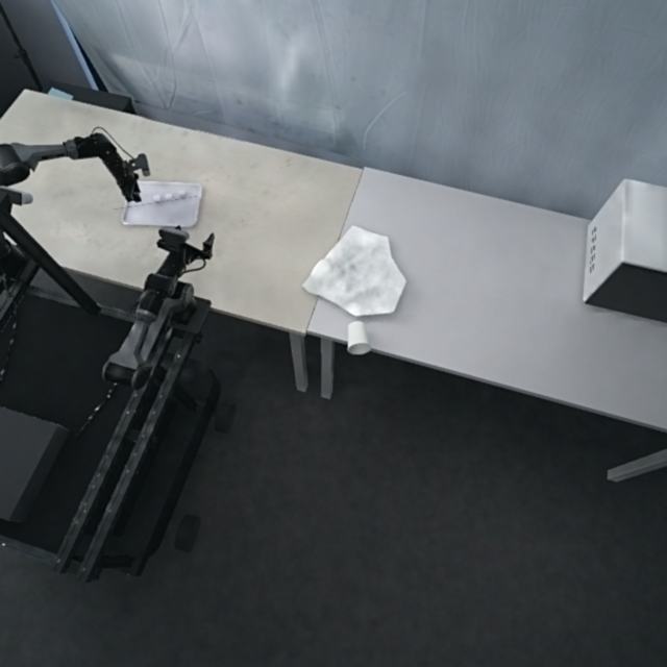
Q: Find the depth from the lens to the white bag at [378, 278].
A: Approximately 5.3 ft.
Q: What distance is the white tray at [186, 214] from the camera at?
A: 5.8 ft from the camera.
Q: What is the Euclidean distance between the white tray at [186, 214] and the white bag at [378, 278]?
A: I'd say 2.3 ft.
